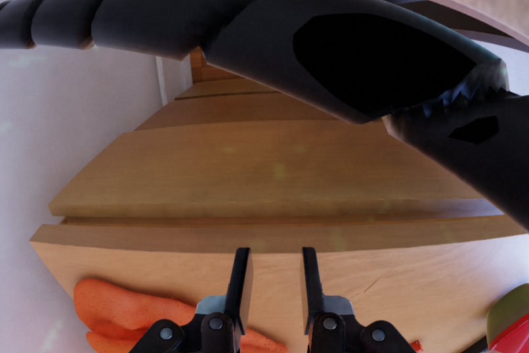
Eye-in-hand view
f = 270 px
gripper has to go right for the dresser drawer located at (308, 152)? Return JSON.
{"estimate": true}
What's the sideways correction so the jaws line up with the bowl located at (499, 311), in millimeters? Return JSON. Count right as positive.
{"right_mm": 287}
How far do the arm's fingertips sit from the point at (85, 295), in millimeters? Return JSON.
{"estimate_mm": 220}
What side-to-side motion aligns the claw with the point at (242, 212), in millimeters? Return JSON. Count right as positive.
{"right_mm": -29}
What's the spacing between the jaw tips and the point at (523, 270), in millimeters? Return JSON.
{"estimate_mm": 322}
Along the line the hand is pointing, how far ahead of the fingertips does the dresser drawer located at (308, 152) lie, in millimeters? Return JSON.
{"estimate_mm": 176}
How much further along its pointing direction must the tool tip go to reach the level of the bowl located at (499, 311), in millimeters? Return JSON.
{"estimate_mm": 19}
